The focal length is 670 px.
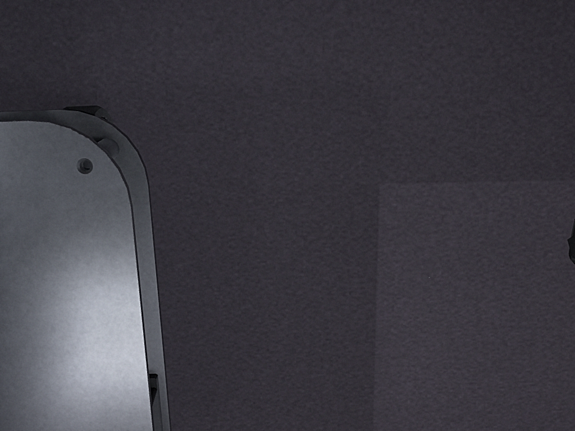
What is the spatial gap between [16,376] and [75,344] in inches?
2.36

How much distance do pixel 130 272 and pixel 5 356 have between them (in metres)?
0.132

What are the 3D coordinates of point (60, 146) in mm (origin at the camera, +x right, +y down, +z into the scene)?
(-177, -54, 522)

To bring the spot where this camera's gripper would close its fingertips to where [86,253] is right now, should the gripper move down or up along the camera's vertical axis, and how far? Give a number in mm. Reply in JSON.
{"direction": "down", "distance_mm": 36}

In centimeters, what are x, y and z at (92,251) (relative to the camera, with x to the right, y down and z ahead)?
(-15.9, 3.0, 54.5)

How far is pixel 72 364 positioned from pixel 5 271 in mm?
97

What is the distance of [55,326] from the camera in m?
0.560

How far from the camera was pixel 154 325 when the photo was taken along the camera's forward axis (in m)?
0.653

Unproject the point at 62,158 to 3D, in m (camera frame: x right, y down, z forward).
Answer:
(-0.176, -0.045, 0.524)

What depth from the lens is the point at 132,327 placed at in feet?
1.847

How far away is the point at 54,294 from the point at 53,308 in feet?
0.043

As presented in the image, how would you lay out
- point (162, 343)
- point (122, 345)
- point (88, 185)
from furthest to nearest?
point (162, 343) → point (122, 345) → point (88, 185)

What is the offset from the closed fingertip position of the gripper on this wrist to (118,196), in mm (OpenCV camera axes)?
(-133, -10, 442)

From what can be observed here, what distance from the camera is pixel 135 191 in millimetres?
618

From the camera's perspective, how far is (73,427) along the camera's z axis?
0.585 meters

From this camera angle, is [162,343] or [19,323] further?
[162,343]

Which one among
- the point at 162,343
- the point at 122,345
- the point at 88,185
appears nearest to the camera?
the point at 88,185

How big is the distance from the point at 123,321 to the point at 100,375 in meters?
0.055

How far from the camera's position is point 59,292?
55.3 cm

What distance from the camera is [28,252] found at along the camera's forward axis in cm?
54.3

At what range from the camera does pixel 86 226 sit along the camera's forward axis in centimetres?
53.9

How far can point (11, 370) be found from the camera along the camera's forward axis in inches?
22.41

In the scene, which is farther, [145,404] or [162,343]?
[162,343]

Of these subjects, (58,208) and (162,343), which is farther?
(162,343)

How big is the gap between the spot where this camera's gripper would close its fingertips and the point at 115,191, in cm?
46.1

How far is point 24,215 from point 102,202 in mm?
63
